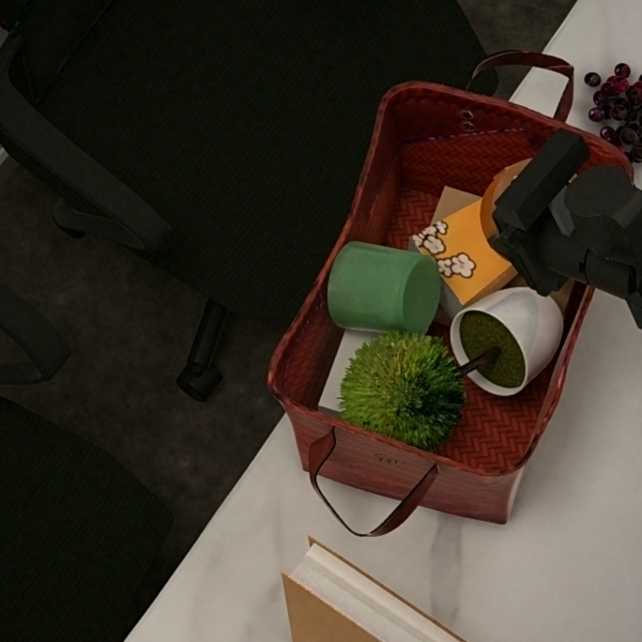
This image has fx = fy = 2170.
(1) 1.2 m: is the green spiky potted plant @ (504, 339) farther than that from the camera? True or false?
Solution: True.
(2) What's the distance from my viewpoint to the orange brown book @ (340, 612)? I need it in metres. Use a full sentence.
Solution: The orange brown book @ (340, 612) has a depth from the camera of 1.80 m.
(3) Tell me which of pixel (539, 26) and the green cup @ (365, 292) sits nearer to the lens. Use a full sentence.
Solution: Of pixel (539, 26) and the green cup @ (365, 292), the shallower in depth is the green cup @ (365, 292).
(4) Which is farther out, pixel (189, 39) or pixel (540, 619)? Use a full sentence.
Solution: Looking at pixel (189, 39) and pixel (540, 619), the one further back is pixel (189, 39).
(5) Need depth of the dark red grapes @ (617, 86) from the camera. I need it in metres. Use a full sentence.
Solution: The photo places the dark red grapes @ (617, 86) at a depth of 2.23 m.
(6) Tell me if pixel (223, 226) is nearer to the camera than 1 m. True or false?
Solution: False.
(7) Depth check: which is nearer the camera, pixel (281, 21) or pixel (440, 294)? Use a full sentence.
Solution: In this photo, of pixel (281, 21) and pixel (440, 294), the one closer to the camera is pixel (440, 294).
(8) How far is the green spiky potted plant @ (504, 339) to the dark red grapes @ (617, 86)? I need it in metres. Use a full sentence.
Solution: distance from the green spiky potted plant @ (504, 339) to the dark red grapes @ (617, 86) is roughly 0.34 m
